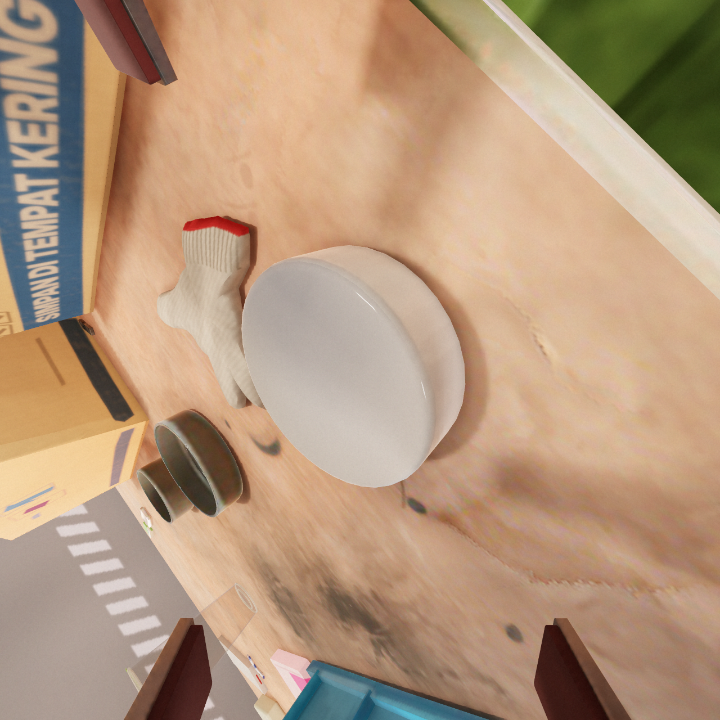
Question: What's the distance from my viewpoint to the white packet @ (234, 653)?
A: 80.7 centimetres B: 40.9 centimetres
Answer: A

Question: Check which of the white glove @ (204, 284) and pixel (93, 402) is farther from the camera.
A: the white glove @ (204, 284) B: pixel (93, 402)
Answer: B

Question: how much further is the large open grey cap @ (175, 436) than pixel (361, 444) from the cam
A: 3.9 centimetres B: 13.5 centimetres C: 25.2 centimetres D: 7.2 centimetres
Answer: C

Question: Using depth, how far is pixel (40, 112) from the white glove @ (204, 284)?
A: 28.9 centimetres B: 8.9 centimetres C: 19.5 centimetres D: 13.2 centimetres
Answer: D

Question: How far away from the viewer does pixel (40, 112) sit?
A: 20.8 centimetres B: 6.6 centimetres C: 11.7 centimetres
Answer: A

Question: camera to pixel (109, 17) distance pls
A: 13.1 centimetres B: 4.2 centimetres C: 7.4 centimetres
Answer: C

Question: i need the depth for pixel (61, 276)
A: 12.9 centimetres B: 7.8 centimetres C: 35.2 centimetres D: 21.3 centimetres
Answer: C

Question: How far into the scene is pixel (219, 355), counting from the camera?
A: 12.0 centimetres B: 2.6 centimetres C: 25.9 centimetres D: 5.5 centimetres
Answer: C

